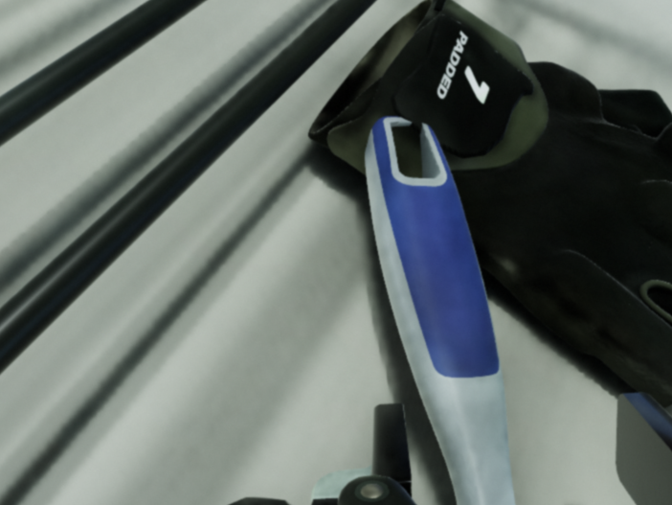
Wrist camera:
Q: How much distance lies between the black wire rack located at <135, 211> and the spot at pixel <326, 197>, point to point, in mm?
A: 91 millimeters
Q: Let me know the depth of the black wire rack located at <135, 211>. Use mm.
A: 156 millimeters
Q: Need depth of the spot at pixel <540, 89> from the camera. Use mm.
A: 260 millimeters
Q: How far is it from the spot at pixel <145, 491> over to the spot at pixel <376, 460>, in mm?
A: 62 millimeters
